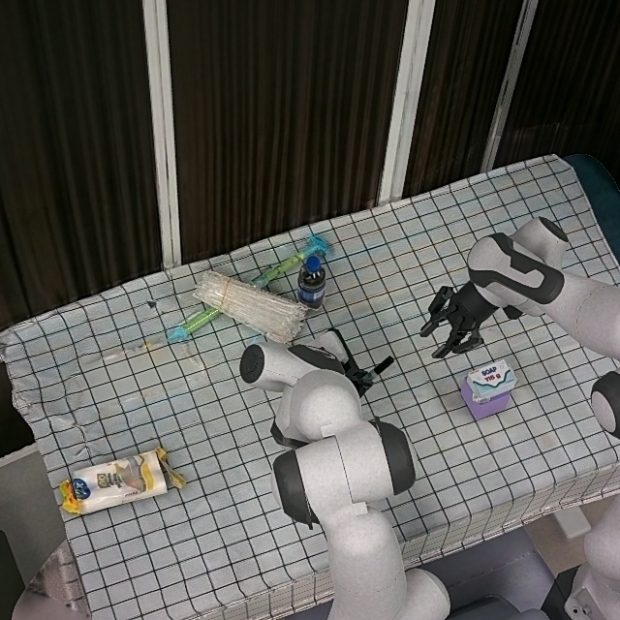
(1) Please estimate how far the purple cube near (497, 404) lies from the dark cola bottle near (307, 295). (Unit: m) Reply in plain English.
Solution: Between the purple cube near (497, 404) and the dark cola bottle near (307, 295), the distance is 0.44 meters.
(2) From this vantage point, how far off is the purple cube near (497, 404), in m? Reply in plain English.
Solution: The camera sees the purple cube near (497, 404) at a depth of 2.91 meters.
(3) Along the viewing direction, how far away is the dark cola bottle near (307, 295), in m? Reply in plain English.
Solution: From the lens, the dark cola bottle near (307, 295) is about 2.98 meters away.
